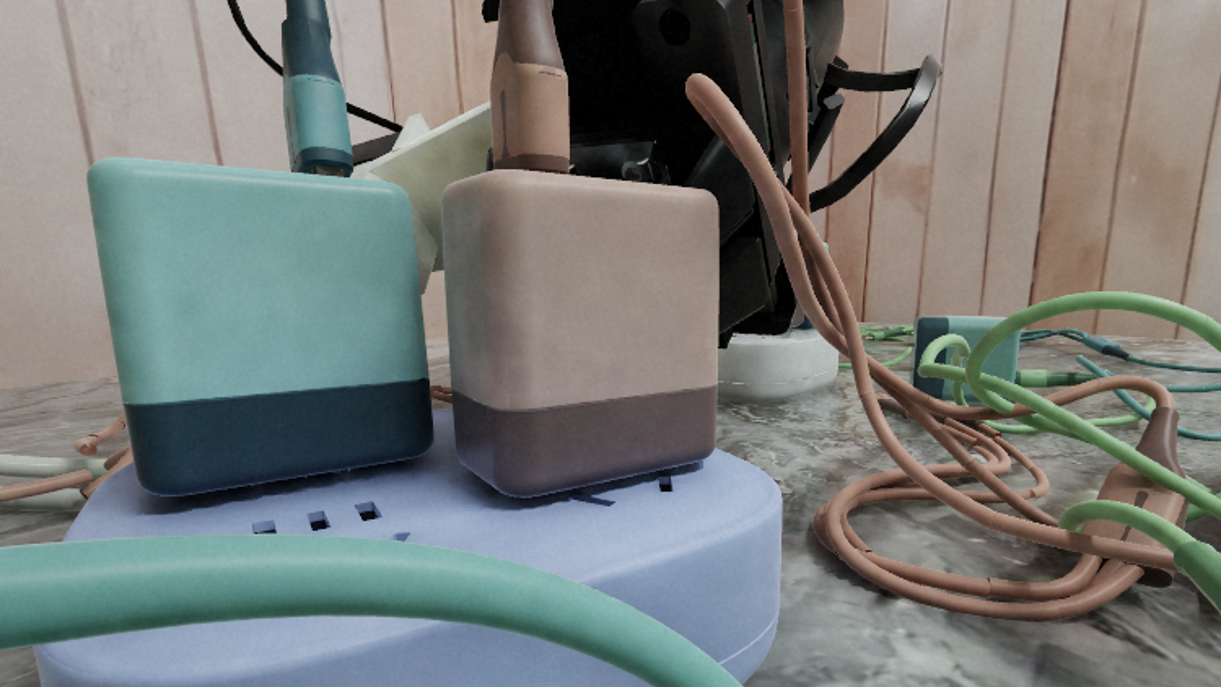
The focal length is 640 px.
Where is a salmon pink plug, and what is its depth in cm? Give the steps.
Location: (588, 298)
Endpoints: (442, 242), (719, 229)
Span in pixels = √((719 - 442)² + (242 - 229)²) = 277 px
True span ≈ 4.3 cm
Depth = focal length · true span / span in pixels = 640 · 4.3 / 277 = 9.9 cm
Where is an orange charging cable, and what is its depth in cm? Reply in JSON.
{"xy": [1142, 560], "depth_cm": 11.1}
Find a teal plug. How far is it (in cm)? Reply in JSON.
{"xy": [287, 297], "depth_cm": 9.5}
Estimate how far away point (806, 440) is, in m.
0.245
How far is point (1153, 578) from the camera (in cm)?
12.5
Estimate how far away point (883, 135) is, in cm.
19.2
